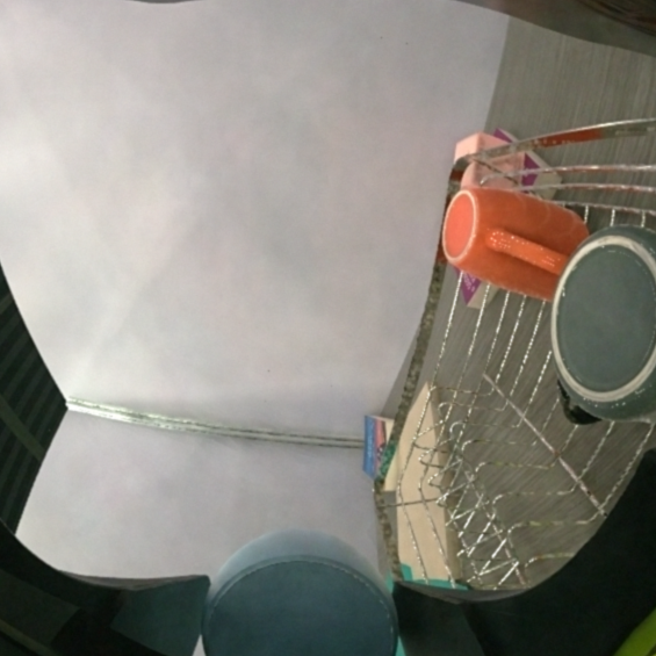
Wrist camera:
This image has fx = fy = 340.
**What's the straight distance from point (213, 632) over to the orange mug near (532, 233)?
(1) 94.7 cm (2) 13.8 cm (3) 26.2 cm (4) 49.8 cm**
(3) 26.2 cm

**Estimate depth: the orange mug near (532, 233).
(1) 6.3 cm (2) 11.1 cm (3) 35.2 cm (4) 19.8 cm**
(4) 19.8 cm

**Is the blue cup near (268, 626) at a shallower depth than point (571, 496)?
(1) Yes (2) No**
(1) Yes

